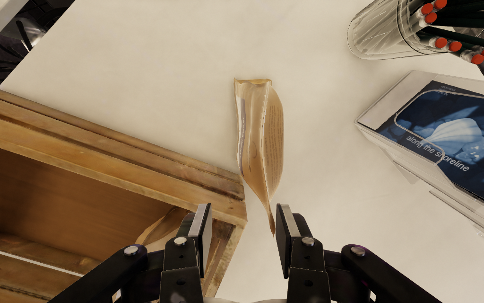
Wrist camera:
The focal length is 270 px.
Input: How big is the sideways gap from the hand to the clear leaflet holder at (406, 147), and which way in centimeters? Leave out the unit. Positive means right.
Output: 18.3
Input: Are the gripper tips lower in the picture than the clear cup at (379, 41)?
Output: yes
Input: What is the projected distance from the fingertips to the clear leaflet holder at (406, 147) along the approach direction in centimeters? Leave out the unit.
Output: 14.8
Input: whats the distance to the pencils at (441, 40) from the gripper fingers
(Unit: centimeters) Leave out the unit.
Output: 19.4
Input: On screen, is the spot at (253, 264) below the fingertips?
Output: yes
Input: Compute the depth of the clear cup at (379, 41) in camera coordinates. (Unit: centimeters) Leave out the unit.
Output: 28.2
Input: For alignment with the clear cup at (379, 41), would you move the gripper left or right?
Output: right
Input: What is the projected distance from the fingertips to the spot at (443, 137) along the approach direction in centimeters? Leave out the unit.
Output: 14.9
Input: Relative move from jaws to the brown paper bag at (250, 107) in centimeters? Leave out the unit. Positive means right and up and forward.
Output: 0.7, 5.6, 12.4
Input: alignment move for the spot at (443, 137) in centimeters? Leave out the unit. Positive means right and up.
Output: 22.4, 2.1
